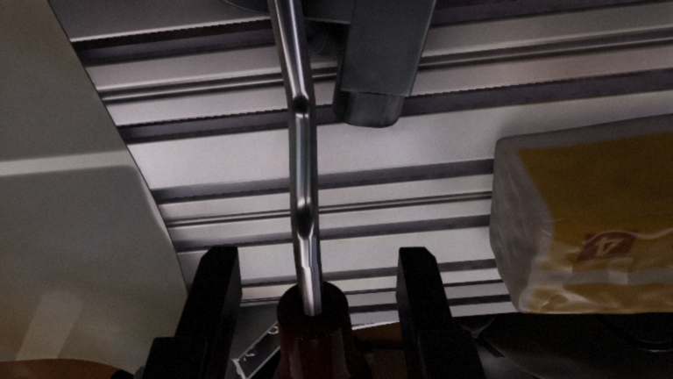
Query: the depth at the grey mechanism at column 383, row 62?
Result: 17.2 cm
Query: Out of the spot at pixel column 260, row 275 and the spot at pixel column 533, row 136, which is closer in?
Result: the spot at pixel column 533, row 136
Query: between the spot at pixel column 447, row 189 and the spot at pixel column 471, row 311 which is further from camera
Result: the spot at pixel column 471, row 311
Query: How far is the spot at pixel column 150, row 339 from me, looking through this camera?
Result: 31.9 cm
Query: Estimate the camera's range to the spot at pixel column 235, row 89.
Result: 20.5 cm
